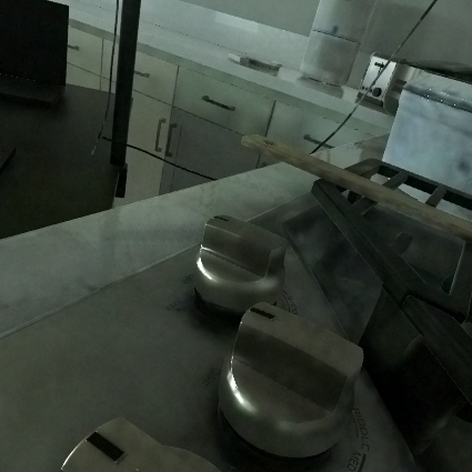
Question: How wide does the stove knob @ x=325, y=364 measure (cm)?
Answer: 4.1

